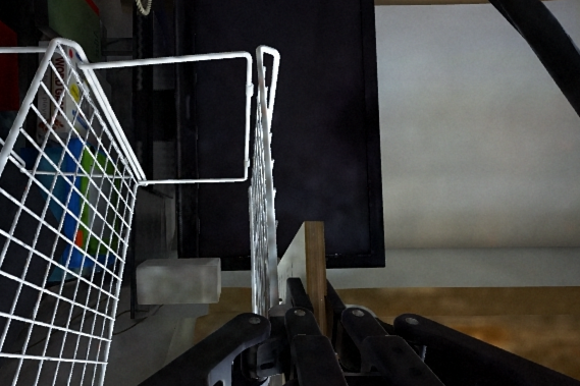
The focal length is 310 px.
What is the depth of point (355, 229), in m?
0.92
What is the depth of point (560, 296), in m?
0.86
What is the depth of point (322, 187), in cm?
93.2
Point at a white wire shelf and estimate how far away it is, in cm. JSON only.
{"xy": [262, 155], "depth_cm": 30.8}
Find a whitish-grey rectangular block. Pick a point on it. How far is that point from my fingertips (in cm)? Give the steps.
Where the fingertips would meet: pixel (305, 295), depth ≈ 16.8 cm
Whitish-grey rectangular block: pixel (203, 272), depth ≈ 76.2 cm
Forward = object depth − fingertip depth = 76.2 − 16.8 = 59.4 cm
Right of the fingertips ≈ -13.7 cm
Down from the fingertips ≈ 9.1 cm
Total distance = √(forward² + right² + down²) = √(59.4² + (-13.7)² + 9.1²) = 61.6 cm
